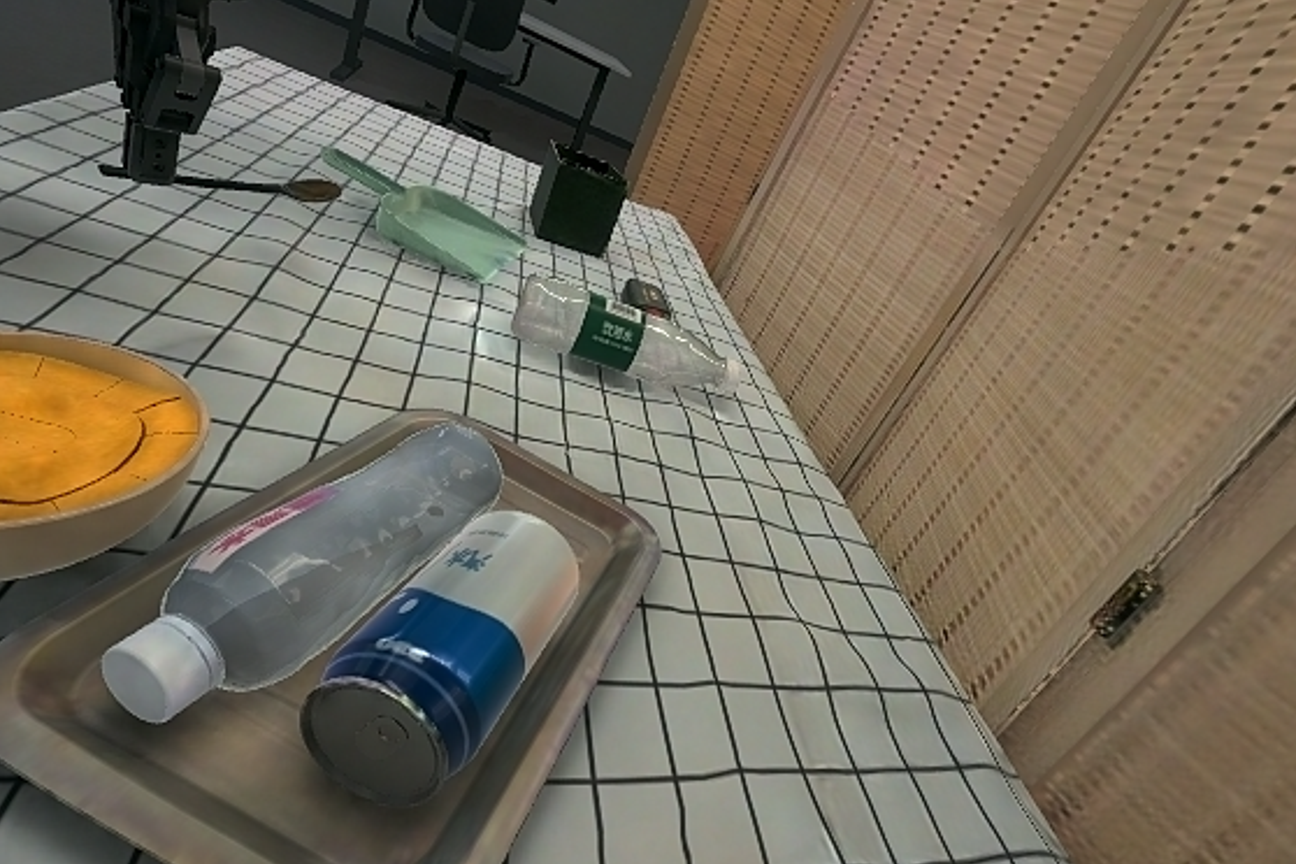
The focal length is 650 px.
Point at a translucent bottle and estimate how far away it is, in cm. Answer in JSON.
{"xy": [384, 530], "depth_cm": 28.0}
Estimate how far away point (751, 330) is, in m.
1.139
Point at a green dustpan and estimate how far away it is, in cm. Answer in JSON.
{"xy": [472, 231], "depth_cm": 73.2}
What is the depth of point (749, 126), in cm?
150.3
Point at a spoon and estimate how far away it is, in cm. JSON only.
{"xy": [314, 191], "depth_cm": 50.5}
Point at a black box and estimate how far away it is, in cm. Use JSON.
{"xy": [586, 193], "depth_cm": 80.5}
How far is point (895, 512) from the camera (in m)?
0.759
